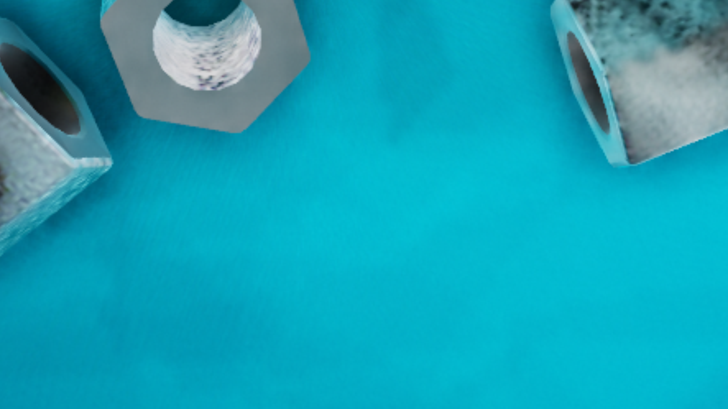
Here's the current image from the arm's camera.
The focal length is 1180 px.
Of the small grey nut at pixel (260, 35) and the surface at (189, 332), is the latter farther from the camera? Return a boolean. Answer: True
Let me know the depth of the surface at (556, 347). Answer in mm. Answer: 156 mm.
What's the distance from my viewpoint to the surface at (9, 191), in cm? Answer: 11.2 cm.
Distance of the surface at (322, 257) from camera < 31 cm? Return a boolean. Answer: True
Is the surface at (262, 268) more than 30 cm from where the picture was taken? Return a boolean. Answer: False
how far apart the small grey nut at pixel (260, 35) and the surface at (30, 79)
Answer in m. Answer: 0.030 m.
